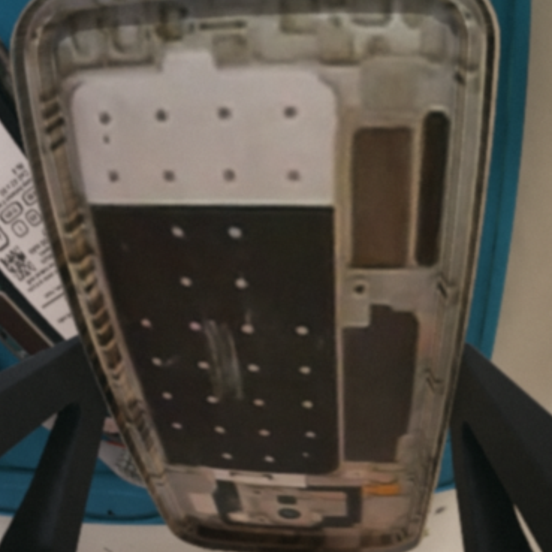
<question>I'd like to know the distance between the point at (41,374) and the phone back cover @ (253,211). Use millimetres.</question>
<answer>46 millimetres</answer>
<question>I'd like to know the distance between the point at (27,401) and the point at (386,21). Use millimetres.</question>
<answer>80 millimetres</answer>
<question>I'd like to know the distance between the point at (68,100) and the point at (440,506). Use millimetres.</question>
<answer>245 millimetres</answer>
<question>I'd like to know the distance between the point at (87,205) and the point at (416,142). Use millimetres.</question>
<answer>56 millimetres</answer>
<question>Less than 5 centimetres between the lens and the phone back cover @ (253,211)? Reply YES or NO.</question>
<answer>NO</answer>
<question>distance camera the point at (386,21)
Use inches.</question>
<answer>2.3 inches</answer>
